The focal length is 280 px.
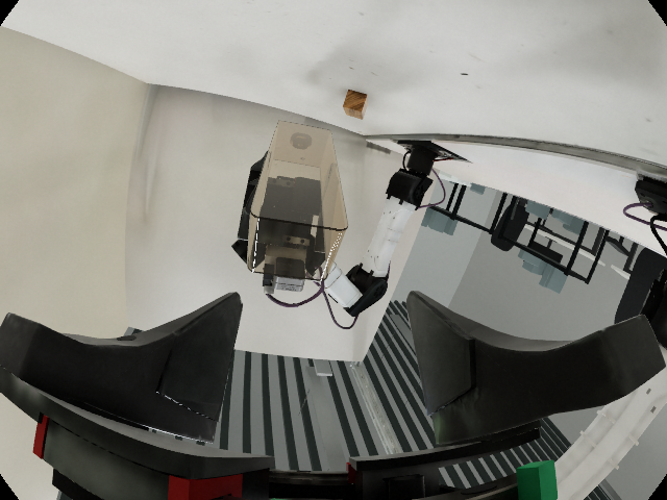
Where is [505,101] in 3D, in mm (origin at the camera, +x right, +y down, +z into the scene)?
(160, -138, 197)

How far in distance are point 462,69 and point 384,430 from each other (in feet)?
3.651

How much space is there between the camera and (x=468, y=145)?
41.5 centimetres

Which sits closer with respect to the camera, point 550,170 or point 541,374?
point 541,374

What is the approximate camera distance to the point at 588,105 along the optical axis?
120 mm

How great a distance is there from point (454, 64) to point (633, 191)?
26.5 centimetres

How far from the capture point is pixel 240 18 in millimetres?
181

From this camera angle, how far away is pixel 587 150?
20.9 cm

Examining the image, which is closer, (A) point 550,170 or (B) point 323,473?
(B) point 323,473

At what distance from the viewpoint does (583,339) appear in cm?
3.3

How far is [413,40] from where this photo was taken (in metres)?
0.162

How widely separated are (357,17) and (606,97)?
183mm

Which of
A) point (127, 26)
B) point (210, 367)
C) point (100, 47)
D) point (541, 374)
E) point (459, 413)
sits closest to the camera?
point (541, 374)

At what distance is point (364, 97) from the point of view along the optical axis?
357 millimetres

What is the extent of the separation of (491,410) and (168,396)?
0.327 ft

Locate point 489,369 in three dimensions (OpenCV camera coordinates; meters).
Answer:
(0.044, 0.034, 0.065)

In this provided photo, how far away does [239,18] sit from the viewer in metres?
0.181

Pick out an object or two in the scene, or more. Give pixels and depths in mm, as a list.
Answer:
- translucent plastic box (286,230): 202 mm
- wood block (354,98): 359 mm
